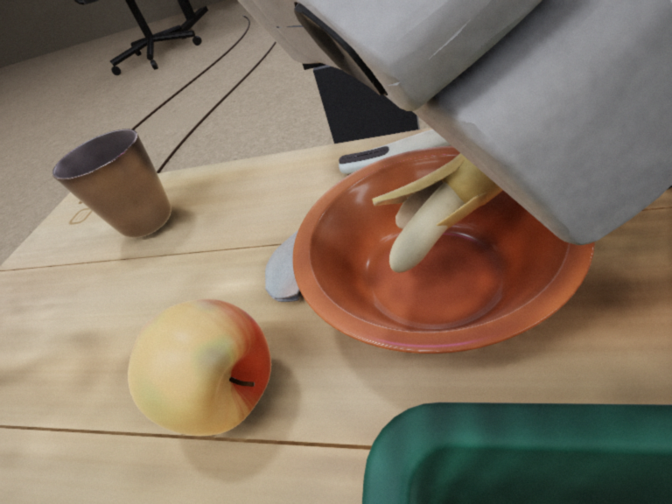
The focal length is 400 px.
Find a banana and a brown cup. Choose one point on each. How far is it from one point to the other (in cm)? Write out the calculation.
Banana: at (471, 190), depth ≈ 21.6 cm
Brown cup: at (129, 182), depth ≈ 33.9 cm
Offset across the image ≈ 24.9 cm
Depth offset = 33.9 − 21.6 = 12.3 cm
Total distance = √(offset across the image² + depth offset²) = √(24.9² + 12.3²) = 27.8 cm
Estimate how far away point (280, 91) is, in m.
1.78
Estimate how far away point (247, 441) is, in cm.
22.2
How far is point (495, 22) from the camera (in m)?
0.08
